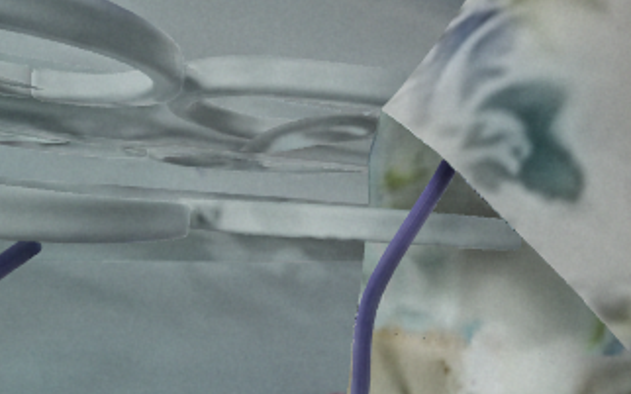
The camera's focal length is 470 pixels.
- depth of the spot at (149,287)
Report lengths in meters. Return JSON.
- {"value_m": 0.421}
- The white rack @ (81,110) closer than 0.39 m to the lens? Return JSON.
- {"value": true}
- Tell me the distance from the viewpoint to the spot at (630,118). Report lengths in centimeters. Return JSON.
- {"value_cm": 8.4}
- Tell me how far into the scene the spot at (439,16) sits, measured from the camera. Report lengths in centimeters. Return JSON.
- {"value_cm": 54.6}
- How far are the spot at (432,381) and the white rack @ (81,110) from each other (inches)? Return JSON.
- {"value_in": 6.4}
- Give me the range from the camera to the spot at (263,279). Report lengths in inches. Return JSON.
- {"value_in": 17.9}
